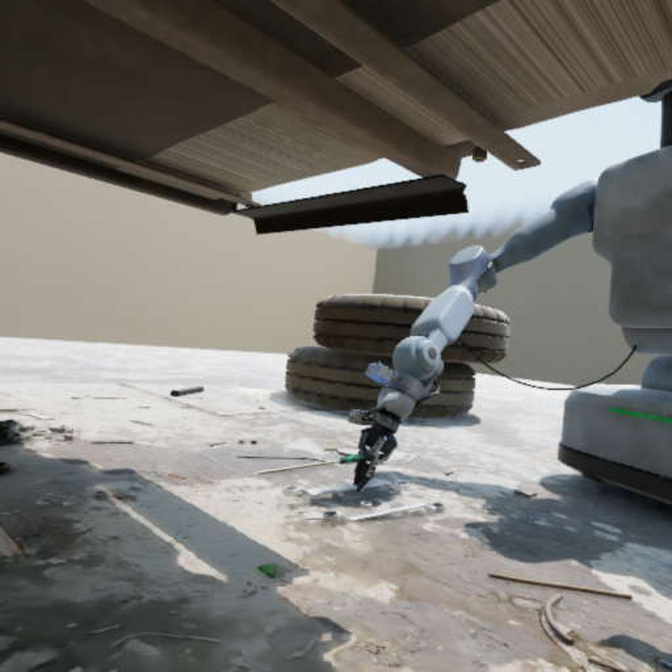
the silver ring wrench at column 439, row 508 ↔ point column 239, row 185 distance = 30.0 inches
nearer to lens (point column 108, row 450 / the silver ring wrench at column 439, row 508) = the silver ring wrench at column 439, row 508
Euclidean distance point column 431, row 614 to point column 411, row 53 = 24.8 inches
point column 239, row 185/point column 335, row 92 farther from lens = point column 239, row 185
